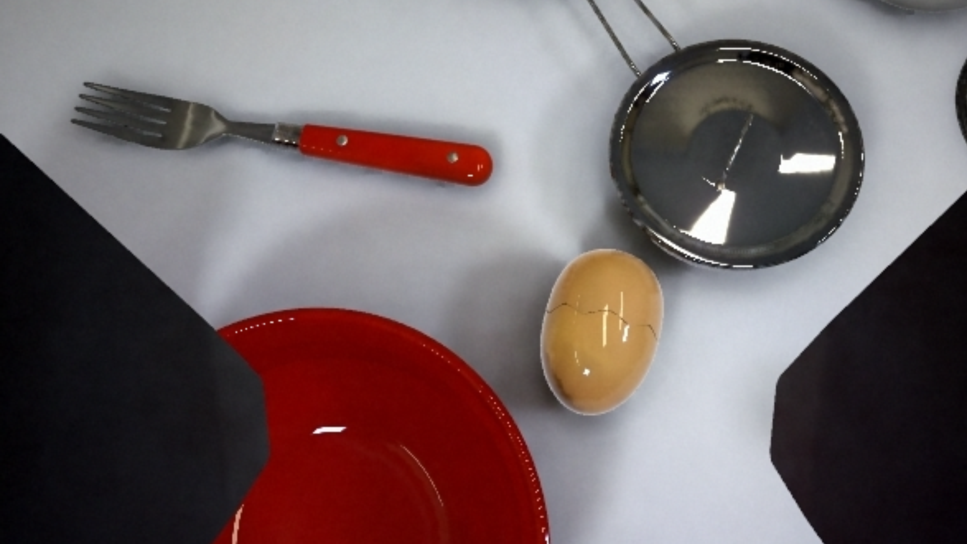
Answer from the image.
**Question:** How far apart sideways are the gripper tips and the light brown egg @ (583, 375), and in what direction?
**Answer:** That's 2.1 cm to the right.

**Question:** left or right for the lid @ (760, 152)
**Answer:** That's right.

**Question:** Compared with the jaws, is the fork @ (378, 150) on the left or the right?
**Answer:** My answer: left.

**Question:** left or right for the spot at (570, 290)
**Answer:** Pretty sure it's right.

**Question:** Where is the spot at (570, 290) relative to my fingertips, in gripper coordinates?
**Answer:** Go 1.7 cm to the right, 3.6 cm down and 17.3 cm forward.

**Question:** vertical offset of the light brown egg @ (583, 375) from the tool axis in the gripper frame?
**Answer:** Shift 6.2 cm down.

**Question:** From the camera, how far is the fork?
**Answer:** About 32.8 cm.

